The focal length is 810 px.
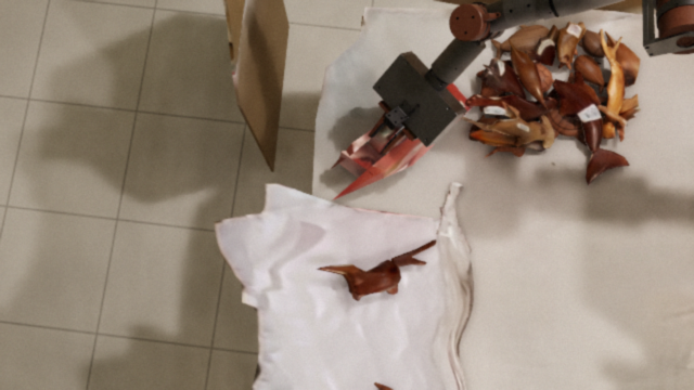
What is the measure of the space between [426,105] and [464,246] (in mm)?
304

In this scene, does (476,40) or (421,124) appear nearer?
(476,40)

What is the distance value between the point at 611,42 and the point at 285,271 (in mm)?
773

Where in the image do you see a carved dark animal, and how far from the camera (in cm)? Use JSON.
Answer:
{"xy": [545, 52], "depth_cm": 155.4}

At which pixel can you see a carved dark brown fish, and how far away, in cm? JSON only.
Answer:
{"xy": [497, 80], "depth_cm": 153.4}

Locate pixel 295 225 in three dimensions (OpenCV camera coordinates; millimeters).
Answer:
(-97, 58, 1528)

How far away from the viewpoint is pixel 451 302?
148.4cm

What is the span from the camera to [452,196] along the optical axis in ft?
5.028

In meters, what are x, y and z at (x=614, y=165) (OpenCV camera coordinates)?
(0.504, -0.056, 1.525)

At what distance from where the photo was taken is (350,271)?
1.449 metres

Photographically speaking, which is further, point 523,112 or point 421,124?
point 523,112

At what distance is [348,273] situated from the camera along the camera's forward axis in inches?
57.05

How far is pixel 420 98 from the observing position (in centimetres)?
136.7

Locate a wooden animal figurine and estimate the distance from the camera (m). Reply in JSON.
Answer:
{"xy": [570, 128], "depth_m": 1.537}

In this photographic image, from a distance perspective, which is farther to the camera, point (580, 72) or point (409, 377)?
point (580, 72)

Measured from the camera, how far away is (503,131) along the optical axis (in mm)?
1529

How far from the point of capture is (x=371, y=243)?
1.518 meters

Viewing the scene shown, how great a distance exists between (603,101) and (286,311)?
2.379 feet

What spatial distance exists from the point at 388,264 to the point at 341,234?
11.7cm

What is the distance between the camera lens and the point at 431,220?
60.28 inches
